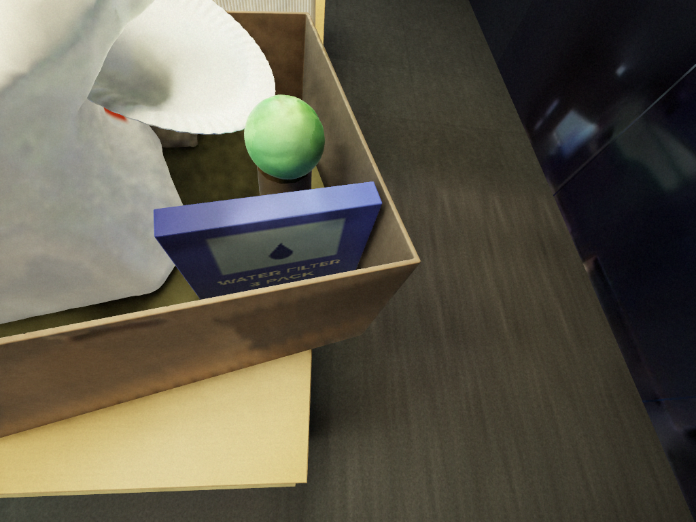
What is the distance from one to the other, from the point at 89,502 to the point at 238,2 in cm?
134.2

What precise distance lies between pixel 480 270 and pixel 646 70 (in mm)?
1040

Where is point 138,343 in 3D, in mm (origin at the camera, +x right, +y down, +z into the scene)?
(-167, 66, 256)

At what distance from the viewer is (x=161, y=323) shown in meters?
0.234

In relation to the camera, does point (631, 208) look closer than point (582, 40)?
Yes

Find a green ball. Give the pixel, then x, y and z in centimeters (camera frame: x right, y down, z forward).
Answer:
(279, 133), at (-6.1, -11.3, 28.4)

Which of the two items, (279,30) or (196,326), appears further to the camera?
(279,30)

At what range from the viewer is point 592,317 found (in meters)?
1.451

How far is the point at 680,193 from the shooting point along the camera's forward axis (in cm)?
118.7

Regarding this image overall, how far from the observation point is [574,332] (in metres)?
1.402

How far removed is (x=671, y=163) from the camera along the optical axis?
121.7 centimetres

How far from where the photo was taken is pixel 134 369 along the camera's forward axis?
1.022ft

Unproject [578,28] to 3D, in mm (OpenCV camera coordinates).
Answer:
(1179, -1186, 1635)

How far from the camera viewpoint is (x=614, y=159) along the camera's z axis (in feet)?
4.709

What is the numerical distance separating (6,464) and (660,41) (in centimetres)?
215.6

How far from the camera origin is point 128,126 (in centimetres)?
34.8

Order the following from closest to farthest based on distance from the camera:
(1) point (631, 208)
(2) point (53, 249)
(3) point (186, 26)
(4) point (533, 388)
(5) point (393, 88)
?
1. (2) point (53, 249)
2. (3) point (186, 26)
3. (4) point (533, 388)
4. (1) point (631, 208)
5. (5) point (393, 88)

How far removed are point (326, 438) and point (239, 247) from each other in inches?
39.10
